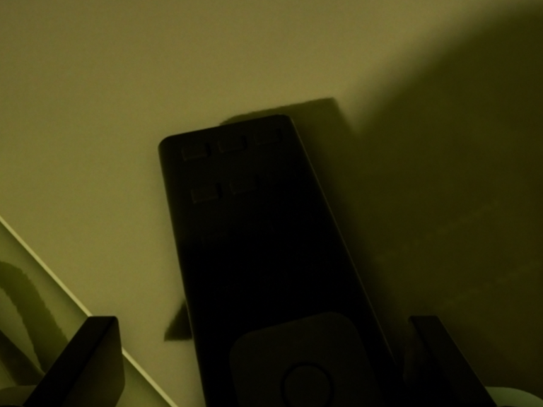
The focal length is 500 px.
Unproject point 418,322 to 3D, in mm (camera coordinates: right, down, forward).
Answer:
(36, 29, 120)

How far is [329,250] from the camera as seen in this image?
145 mm

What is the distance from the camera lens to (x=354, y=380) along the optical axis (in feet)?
0.397

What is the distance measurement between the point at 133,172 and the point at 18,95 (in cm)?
7.1

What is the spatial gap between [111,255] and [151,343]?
3.6cm

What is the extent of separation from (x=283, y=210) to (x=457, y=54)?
0.135 m

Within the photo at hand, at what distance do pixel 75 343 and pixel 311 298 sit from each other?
0.060 m

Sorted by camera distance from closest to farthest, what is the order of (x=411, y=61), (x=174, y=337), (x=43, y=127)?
(x=174, y=337)
(x=43, y=127)
(x=411, y=61)

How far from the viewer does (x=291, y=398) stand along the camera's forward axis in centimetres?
11.9

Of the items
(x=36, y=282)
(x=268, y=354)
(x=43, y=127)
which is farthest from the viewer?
(x=43, y=127)

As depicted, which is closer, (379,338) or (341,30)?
(379,338)

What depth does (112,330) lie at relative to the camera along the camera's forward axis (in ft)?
0.398

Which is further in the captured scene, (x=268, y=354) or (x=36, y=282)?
(x=36, y=282)

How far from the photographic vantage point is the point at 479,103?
0.213 metres

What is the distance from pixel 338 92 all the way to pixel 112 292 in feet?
0.410

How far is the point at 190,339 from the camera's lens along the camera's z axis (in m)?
0.152

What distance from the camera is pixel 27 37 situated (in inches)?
9.49

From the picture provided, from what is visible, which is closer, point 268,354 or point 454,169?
point 268,354

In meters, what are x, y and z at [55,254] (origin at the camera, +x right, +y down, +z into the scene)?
(-0.073, 0.017, 0.169)

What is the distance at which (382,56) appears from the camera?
0.232 m

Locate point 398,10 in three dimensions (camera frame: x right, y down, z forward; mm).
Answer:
(64, -98, 254)

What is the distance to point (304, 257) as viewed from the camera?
5.65 inches

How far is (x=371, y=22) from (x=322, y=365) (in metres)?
0.184
